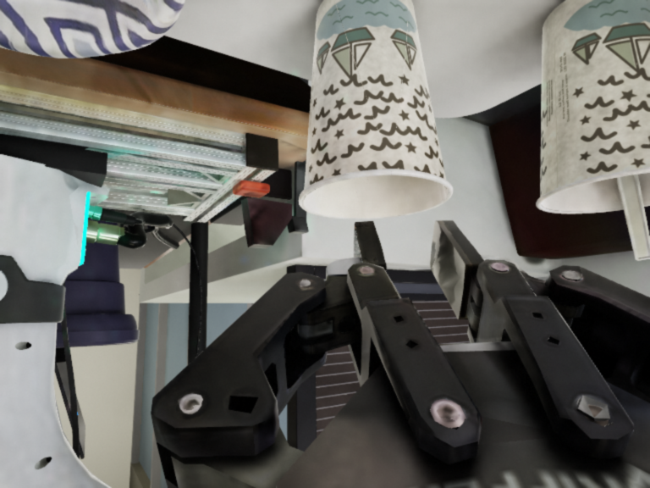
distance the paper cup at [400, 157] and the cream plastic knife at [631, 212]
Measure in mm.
176 millimeters
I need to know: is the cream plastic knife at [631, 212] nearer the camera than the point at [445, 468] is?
no
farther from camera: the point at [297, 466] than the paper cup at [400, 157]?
no
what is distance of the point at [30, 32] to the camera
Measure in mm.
218 millimeters
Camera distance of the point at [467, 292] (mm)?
139 millimeters
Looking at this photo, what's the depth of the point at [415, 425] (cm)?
7.3 centimeters
